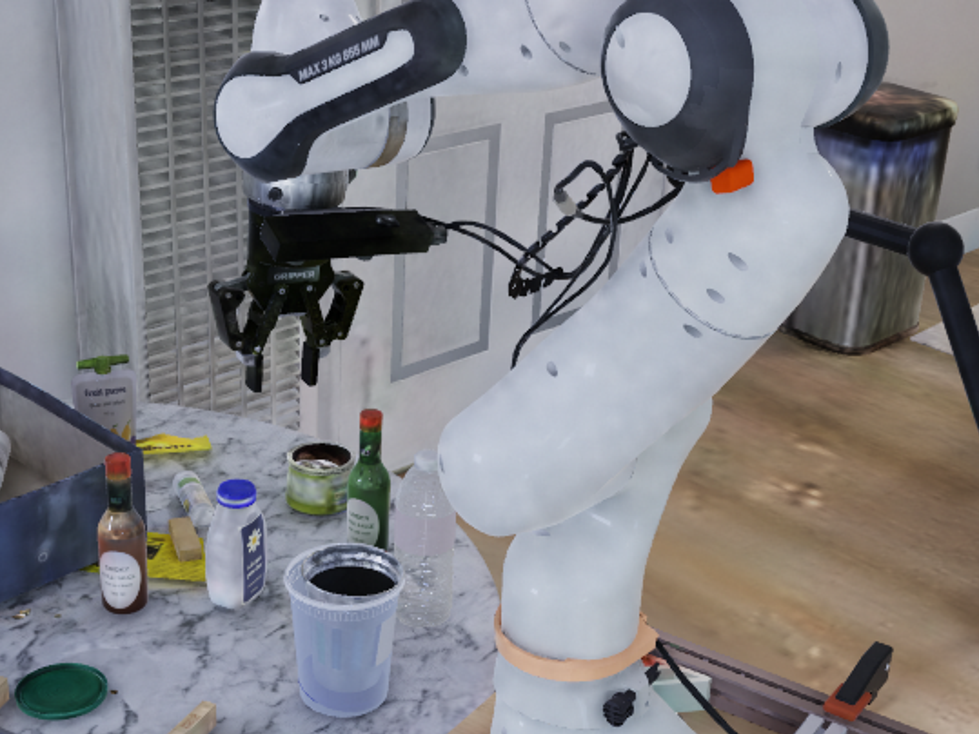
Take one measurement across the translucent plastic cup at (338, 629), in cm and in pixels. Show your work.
True size ≈ 9.8 cm
Endpoints: (294, 636), (395, 622)
Size in the image = √((395 − 294)² + (636 − 622)²) = 102 px
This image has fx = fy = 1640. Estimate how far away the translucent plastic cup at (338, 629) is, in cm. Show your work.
Distance = focal length × true size / size in the image = 1640 × 9.8 / 102 = 157.6 cm
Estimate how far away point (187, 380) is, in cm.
288.9
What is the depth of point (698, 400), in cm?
114.7
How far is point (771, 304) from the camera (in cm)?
106.9
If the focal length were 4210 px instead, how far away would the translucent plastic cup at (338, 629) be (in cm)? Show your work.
Distance = focal length × true size / size in the image = 4210 × 9.8 / 102 = 404.5 cm
